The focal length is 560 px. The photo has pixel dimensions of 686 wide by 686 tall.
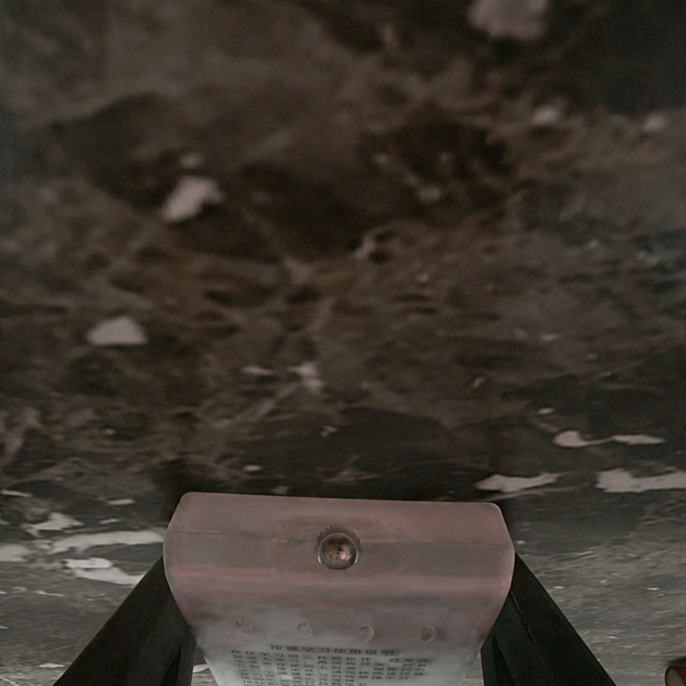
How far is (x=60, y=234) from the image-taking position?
52mm

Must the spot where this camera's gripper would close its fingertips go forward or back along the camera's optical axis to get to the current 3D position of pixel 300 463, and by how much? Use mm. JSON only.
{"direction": "back", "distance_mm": 19}

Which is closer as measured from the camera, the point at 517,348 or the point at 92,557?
the point at 517,348

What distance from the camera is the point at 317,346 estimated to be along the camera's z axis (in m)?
0.063

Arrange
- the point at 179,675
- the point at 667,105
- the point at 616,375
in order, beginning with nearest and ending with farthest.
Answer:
the point at 667,105 → the point at 616,375 → the point at 179,675

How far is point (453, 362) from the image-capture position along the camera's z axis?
0.214ft

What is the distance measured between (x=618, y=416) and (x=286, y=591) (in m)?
0.049

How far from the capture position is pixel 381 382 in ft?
0.222

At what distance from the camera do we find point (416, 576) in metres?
0.074

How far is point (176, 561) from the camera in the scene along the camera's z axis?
0.075 meters

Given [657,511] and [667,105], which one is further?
[657,511]

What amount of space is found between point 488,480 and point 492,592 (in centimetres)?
1.7

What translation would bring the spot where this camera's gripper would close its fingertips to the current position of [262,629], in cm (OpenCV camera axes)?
(-1.1, 0.0, -2.0)

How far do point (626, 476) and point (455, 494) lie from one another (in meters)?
0.025

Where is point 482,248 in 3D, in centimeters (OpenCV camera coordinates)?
(1.3, -0.9, 5.3)

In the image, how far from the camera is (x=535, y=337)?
62mm

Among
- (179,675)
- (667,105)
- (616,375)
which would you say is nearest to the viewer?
(667,105)

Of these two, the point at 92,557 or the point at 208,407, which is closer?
the point at 208,407

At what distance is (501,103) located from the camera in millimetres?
43

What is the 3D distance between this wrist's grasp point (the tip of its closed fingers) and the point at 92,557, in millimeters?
46

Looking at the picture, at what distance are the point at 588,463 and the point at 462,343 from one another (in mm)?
34

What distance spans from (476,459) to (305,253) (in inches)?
1.70

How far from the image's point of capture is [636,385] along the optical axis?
6.8cm

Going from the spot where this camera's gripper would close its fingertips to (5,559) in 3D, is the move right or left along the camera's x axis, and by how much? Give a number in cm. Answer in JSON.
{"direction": "left", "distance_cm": 6.2}

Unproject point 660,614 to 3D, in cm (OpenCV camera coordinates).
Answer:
(7.3, 6.2, 12.9)

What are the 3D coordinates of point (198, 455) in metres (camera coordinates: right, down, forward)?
(-0.020, 0.016, 0.079)

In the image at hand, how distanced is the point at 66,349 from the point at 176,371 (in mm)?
12
